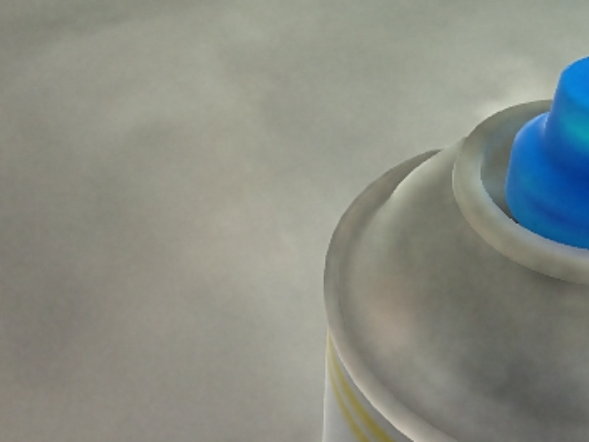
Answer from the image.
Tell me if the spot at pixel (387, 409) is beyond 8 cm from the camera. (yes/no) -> yes
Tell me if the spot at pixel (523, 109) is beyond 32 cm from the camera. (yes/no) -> no
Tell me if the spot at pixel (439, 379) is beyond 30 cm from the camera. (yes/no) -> no
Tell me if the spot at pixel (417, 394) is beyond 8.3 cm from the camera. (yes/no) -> yes
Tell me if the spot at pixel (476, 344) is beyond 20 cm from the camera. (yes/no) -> no
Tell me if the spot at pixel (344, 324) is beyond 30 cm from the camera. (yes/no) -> no
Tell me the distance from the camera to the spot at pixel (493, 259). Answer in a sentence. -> Looking through the camera, the spot at pixel (493, 259) is about 13.1 cm away.
